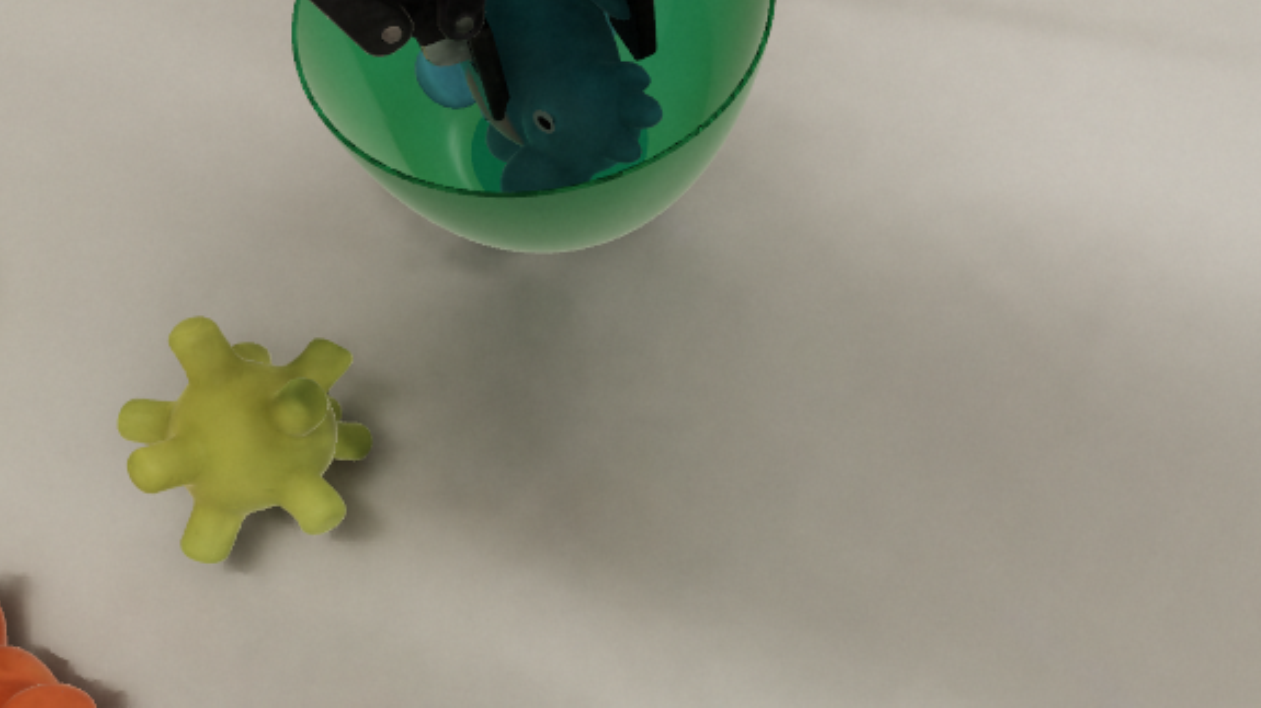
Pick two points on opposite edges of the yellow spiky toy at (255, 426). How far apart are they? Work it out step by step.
True span ≈ 6.2 cm
Edges: (127, 459), (339, 406)
Apparent span = √((339 - 127)² + (459 - 406)²) = 219 px
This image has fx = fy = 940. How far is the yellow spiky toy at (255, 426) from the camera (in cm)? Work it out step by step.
Distance from the camera = focal length × true span / apparent span = 940 × 6.2 / 219 = 26.6 cm
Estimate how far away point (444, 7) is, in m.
0.234
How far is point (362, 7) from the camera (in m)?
0.223
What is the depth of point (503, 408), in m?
0.321
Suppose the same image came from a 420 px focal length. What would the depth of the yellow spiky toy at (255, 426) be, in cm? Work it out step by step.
Distance from the camera = focal length × true span / apparent span = 420 × 6.2 / 219 = 11.9 cm
